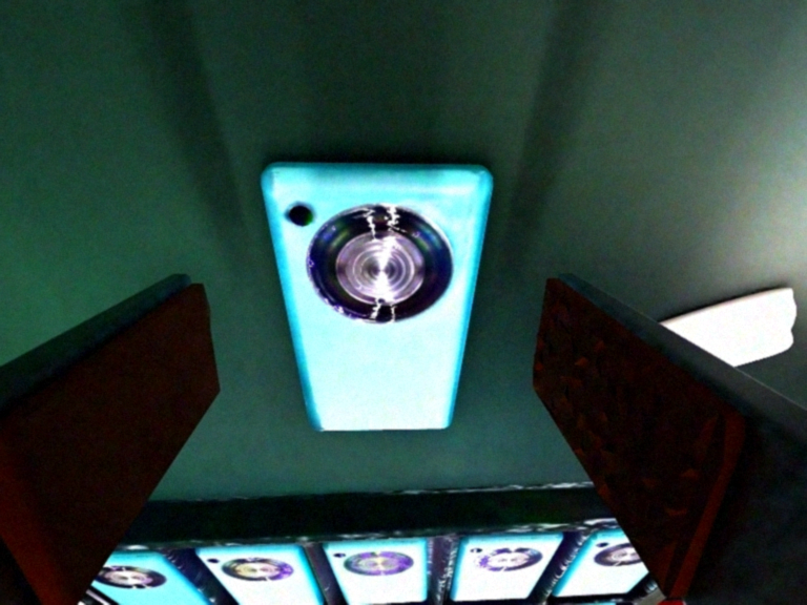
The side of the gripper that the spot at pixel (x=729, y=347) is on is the right.
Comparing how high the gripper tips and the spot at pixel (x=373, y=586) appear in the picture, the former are higher.
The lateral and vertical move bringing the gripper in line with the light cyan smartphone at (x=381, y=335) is 0.1 cm to the right and 1.7 cm down.
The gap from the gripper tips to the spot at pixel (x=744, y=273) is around 11.8 cm.
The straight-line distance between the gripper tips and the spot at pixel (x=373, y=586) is 24.3 cm.
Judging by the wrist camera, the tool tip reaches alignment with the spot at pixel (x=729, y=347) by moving down.
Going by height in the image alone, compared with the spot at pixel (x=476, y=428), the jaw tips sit higher.
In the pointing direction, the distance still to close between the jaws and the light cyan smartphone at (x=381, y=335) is 3.8 cm.
